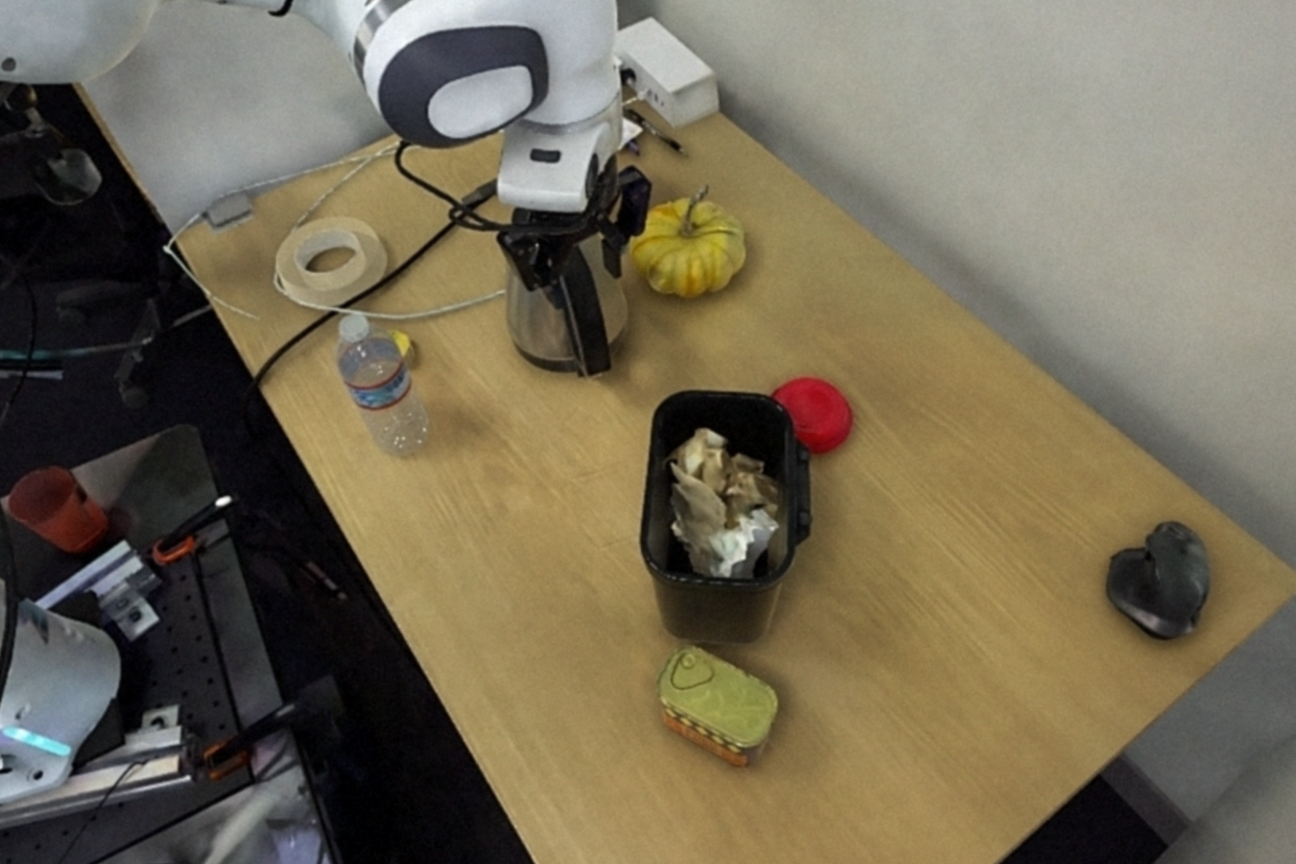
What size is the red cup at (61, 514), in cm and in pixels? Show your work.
Actual size ≈ 10.1 cm
Edges: (24, 477), (93, 546)
Size in pixels = √((93 - 24)² + (546 - 477)²) = 98 px
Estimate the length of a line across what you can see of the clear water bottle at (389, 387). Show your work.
Actual size ≈ 6.2 cm
Edges: (355, 405), (410, 377)
Size in pixels = √((410 - 355)² + (405 - 377)²) = 62 px
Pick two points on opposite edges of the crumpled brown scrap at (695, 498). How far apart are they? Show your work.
Actual size ≈ 11.1 cm
Edges: (686, 549), (708, 429)
Size in pixels = √((708 - 686)² + (549 - 429)²) = 122 px
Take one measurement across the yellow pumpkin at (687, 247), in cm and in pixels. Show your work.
Actual size ≈ 12.9 cm
Edges: (648, 280), (727, 214)
Size in pixels = √((727 - 648)² + (280 - 214)²) = 103 px
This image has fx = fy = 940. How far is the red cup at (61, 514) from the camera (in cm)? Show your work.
Distance from the camera = focal length × actual size / size in pixels = 940 × 10.1 / 98 = 96.9 cm
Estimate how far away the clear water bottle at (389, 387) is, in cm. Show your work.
Distance from the camera = focal length × actual size / size in pixels = 940 × 6.2 / 62 = 94.0 cm
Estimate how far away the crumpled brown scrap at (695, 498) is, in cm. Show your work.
Distance from the camera = focal length × actual size / size in pixels = 940 × 11.1 / 122 = 85.5 cm
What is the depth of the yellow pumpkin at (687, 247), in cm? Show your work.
Distance from the camera = focal length × actual size / size in pixels = 940 × 12.9 / 103 = 117.7 cm
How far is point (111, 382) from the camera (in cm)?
219.3
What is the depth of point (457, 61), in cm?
57.2
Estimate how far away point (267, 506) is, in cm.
197.5
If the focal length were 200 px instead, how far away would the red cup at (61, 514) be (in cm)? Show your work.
Distance from the camera = focal length × actual size / size in pixels = 200 × 10.1 / 98 = 20.6 cm
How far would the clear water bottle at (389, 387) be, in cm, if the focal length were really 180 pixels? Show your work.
Distance from the camera = focal length × actual size / size in pixels = 180 × 6.2 / 62 = 18.0 cm
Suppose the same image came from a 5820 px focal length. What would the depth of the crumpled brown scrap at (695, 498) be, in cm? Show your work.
Distance from the camera = focal length × actual size / size in pixels = 5820 × 11.1 / 122 = 529.5 cm
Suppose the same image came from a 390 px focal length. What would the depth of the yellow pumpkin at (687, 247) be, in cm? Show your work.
Distance from the camera = focal length × actual size / size in pixels = 390 × 12.9 / 103 = 48.8 cm
